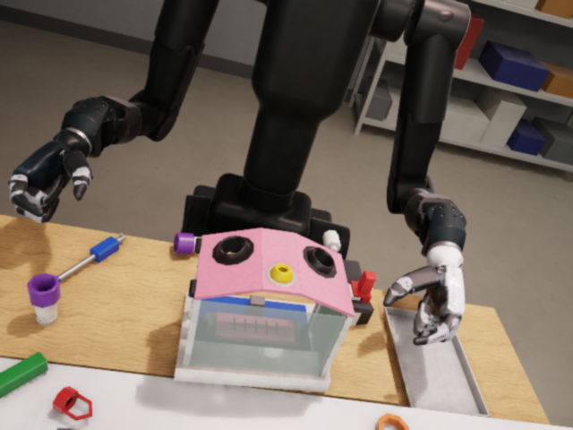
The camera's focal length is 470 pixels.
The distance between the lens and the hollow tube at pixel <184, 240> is 753 mm.
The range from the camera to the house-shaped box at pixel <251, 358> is 583 mm.
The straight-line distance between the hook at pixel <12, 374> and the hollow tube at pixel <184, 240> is 299 mm.
